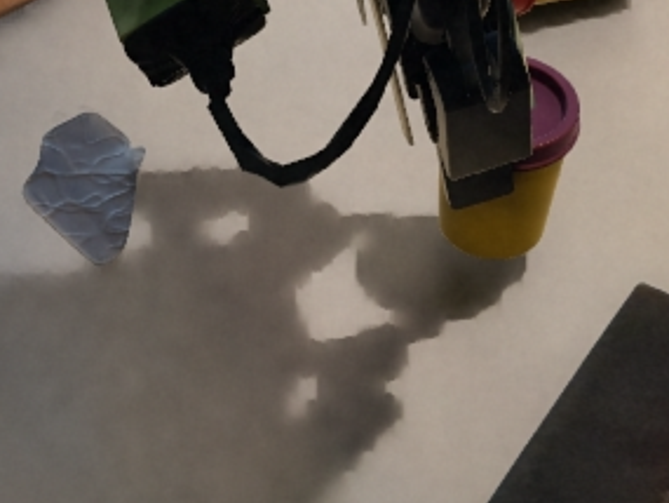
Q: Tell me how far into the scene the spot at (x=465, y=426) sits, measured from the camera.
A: Looking through the camera, the spot at (x=465, y=426) is about 112.1 centimeters away.
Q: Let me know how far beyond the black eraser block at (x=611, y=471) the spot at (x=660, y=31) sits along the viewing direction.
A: Depth-wise, the spot at (x=660, y=31) exceeds the black eraser block at (x=611, y=471) by 19.5 centimeters.
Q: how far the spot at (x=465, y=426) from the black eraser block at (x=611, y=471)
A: The straight-line distance between the spot at (x=465, y=426) and the black eraser block at (x=611, y=471) is 6.4 centimeters.
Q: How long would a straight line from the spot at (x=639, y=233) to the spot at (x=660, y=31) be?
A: A straight line from the spot at (x=639, y=233) to the spot at (x=660, y=31) would be 10.8 centimeters long.
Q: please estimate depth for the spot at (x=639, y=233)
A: The estimated depth of the spot at (x=639, y=233) from the camera is 119.3 centimeters.
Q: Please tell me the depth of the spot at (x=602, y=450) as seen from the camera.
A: The camera is separated from the spot at (x=602, y=450) by 108.1 centimeters.
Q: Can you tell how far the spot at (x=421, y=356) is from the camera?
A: In this image, the depth of the spot at (x=421, y=356) is roughly 114.2 centimeters.
